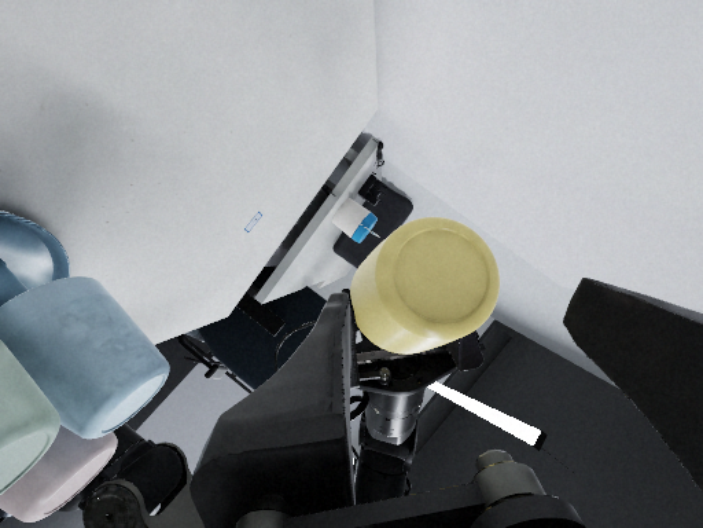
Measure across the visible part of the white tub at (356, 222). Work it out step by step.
True span: about 15.8 cm
Opposite edges: (338, 209), (380, 237)
Apparent span = sqrt((380 - 338)^2 + (237 - 209)^2) = 50 px
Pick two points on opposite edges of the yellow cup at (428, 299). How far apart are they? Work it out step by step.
True span: about 5.6 cm
Opposite edges: (403, 224), (444, 344)
Apparent span = sqrt((444 - 403)^2 + (344 - 224)^2) = 127 px
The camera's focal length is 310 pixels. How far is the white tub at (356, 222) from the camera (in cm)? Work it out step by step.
Distance from the camera = focal length * true span / apparent span = 310 * 15.8 / 50 = 98.0 cm
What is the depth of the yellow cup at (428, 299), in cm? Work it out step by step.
Distance from the camera = focal length * true span / apparent span = 310 * 5.6 / 127 = 13.7 cm
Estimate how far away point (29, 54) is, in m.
0.163
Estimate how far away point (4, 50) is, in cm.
15.5
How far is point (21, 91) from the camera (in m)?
0.170
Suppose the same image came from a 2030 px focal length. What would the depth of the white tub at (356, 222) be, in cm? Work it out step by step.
Distance from the camera = focal length * true span / apparent span = 2030 * 15.8 / 50 = 641.5 cm
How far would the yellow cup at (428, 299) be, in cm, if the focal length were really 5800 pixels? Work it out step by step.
Distance from the camera = focal length * true span / apparent span = 5800 * 5.6 / 127 = 255.7 cm
